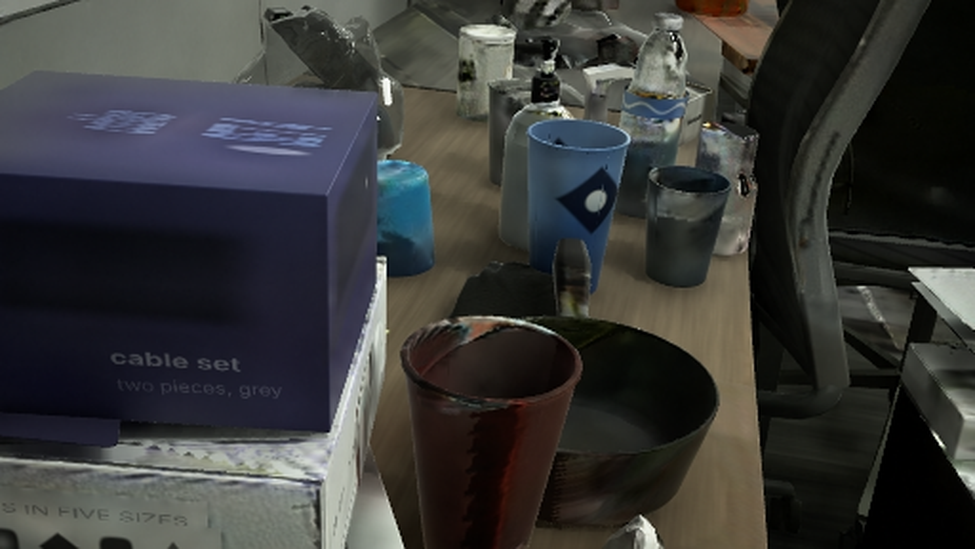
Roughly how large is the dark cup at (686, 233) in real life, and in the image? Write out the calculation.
True size: about 11.1 cm
Edges: (684, 287), (690, 165)
Size in pixels = sqrt((690 - 684)^2 + (287 - 165)^2) = 122 px
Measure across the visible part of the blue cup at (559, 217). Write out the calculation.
True size: about 13.5 cm
Edges: (548, 272), (581, 120)
Size in pixels = sqrt((581 - 548)^2 + (272 - 120)^2) = 156 px
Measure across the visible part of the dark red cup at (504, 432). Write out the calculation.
True size: about 7.6 cm
Edges: (411, 432), (561, 432)
Size in pixels = 561 - 411 = 150 px
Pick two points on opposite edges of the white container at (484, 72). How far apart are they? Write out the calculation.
True size: about 12.2 cm
Edges: (483, 121), (487, 24)
Size in pixels = sqrt((487 - 483)^2 + (121 - 24)^2) = 97 px
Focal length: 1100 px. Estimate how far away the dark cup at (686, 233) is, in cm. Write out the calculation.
Distance from the camera = focal length * true size / size in pixels = 1100 * 11.1 / 122 = 100.1 cm
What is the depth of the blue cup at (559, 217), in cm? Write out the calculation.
Distance from the camera = focal length * true size / size in pixels = 1100 * 13.5 / 156 = 95.2 cm
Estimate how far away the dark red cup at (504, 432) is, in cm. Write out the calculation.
Distance from the camera = focal length * true size / size in pixels = 1100 * 7.6 / 150 = 55.7 cm
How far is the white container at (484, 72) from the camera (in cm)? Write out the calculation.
Distance from the camera = focal length * true size / size in pixels = 1100 * 12.2 / 97 = 138.4 cm
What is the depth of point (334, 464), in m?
0.46
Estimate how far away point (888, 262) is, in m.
1.83
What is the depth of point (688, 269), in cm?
95.9
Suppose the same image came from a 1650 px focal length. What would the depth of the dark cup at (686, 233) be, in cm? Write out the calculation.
Distance from the camera = focal length * true size / size in pixels = 1650 * 11.1 / 122 = 150.1 cm
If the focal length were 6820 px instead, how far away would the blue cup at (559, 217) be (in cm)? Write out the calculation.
Distance from the camera = focal length * true size / size in pixels = 6820 * 13.5 / 156 = 590.2 cm
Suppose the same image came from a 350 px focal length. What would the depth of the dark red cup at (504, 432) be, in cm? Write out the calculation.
Distance from the camera = focal length * true size / size in pixels = 350 * 7.6 / 150 = 17.7 cm
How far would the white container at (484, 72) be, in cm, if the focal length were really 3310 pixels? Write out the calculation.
Distance from the camera = focal length * true size / size in pixels = 3310 * 12.2 / 97 = 416.3 cm
